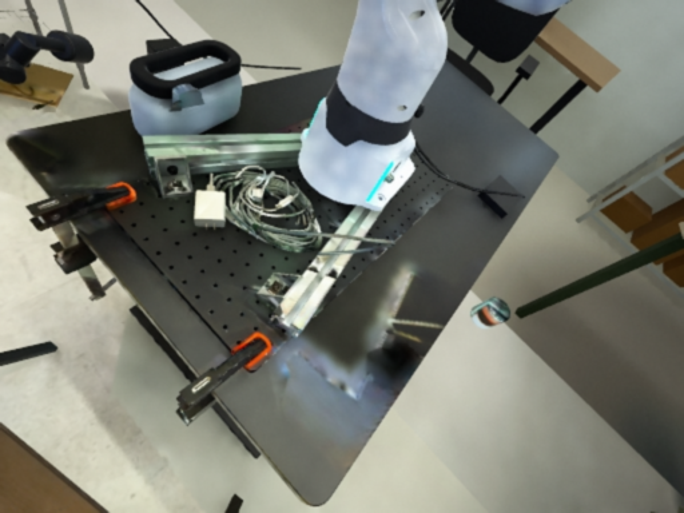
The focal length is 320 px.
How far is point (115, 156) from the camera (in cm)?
45.9
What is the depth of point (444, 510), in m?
1.045
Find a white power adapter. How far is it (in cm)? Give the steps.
Pixel: (206, 210)
Endpoints: (195, 201), (225, 201)
Size in the image = 225 - 195 = 30 px
True size ≈ 3.9 cm
Distance from the camera = focal length * true size / size in the image = 320 * 3.9 / 30 = 41.6 cm
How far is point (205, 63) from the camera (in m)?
0.489
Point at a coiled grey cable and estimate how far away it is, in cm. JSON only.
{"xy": [258, 179], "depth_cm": 48.1}
